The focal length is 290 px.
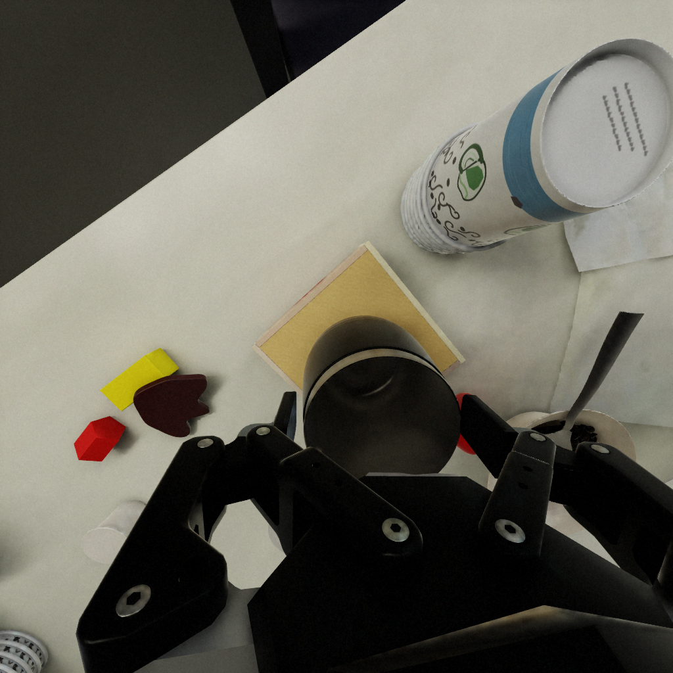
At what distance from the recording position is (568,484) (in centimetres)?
10.3

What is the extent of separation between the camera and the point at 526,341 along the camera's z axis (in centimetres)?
31.8

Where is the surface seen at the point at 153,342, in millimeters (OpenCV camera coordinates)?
(-190, 6, 306)

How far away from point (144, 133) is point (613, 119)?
4.116 ft

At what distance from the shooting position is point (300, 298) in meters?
0.30

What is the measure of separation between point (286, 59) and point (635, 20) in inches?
18.25

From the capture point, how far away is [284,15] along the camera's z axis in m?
0.48

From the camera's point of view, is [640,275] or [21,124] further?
[21,124]

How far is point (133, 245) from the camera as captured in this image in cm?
28.2

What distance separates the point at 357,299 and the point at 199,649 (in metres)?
0.21

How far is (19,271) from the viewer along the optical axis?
1.05 m

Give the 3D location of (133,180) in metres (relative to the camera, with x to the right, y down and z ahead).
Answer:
(-0.682, -0.525, 0.991)

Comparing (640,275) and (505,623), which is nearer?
(505,623)

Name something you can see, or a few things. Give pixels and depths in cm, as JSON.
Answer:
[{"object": "yellow block", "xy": [157, 367], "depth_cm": 28.4}, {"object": "scoop", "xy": [602, 367], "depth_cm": 24.8}]

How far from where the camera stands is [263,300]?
0.979 feet

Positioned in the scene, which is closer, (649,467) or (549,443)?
(549,443)

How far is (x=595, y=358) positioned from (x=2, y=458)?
0.67 m

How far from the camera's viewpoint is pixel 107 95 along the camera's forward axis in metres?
0.93
